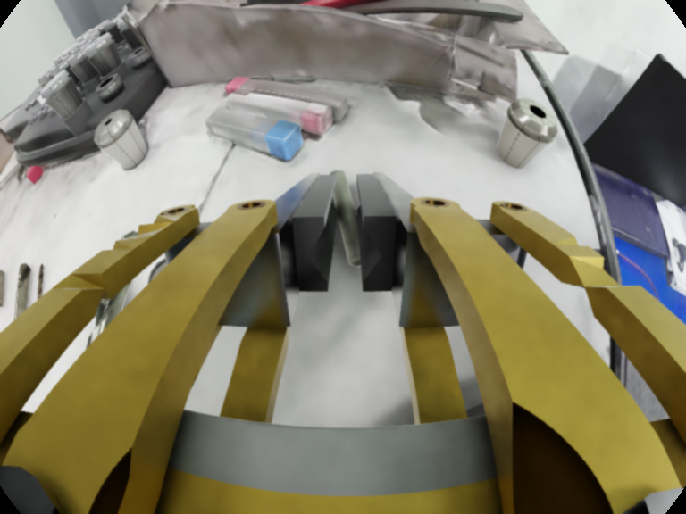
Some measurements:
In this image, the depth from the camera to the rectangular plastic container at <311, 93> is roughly 15 cm.
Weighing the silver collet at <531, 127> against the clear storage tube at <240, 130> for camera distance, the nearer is the silver collet.
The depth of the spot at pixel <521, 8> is 14 cm.
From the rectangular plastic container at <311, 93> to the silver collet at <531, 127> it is 13 cm.
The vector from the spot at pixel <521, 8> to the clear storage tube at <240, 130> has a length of 25 cm.
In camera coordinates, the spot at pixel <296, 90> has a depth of 15 cm.
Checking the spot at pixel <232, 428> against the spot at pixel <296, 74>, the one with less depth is the spot at pixel <232, 428>.
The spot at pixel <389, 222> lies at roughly 6 cm from the camera.
